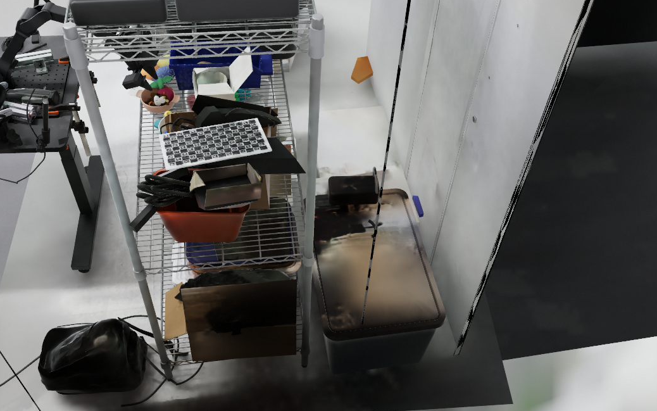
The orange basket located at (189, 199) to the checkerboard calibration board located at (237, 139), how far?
about 0.22 m
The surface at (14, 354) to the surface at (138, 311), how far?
about 0.47 m
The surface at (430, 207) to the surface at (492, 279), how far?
about 0.43 m
